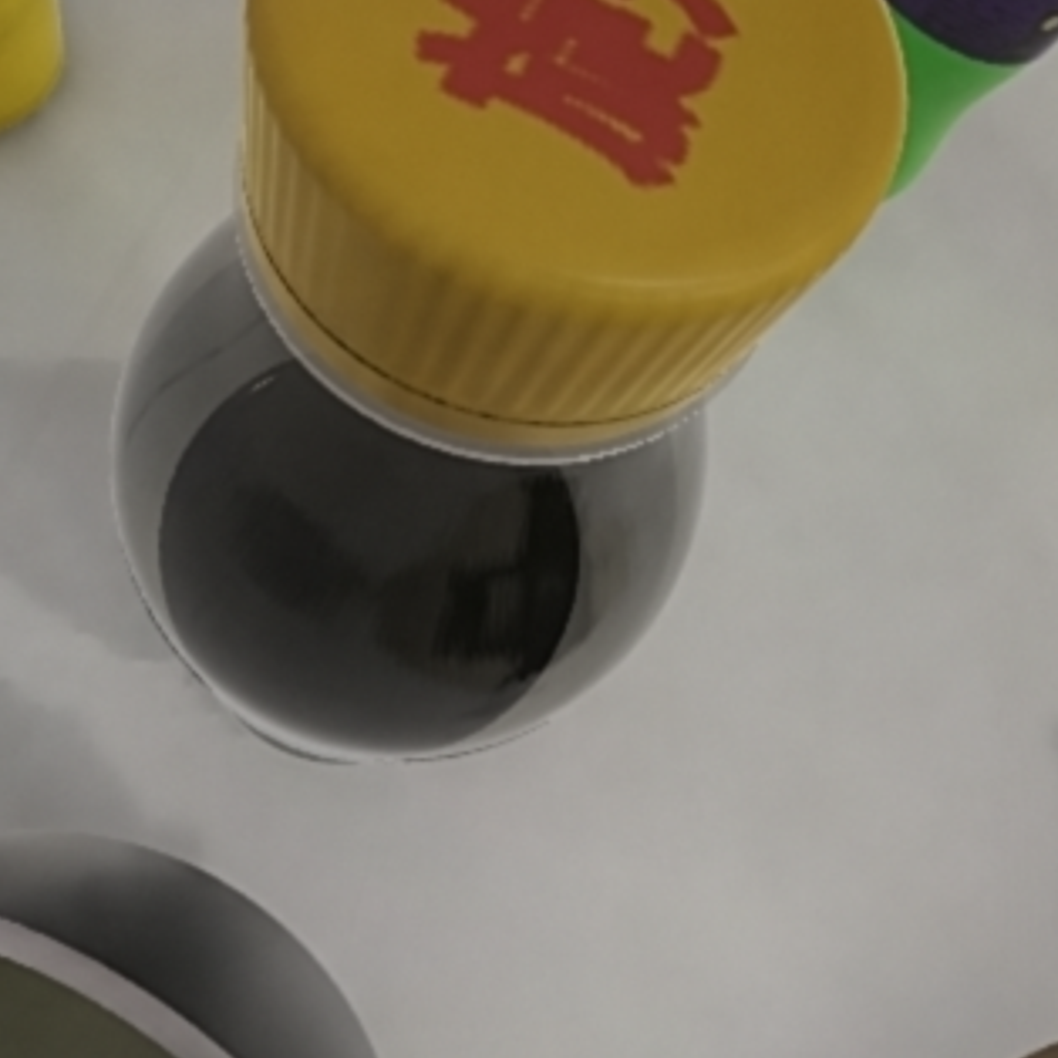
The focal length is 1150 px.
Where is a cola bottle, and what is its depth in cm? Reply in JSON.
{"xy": [267, 544], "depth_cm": 8.6}
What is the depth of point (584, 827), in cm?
28.3
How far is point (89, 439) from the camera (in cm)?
28.4
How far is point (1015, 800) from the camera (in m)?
0.30
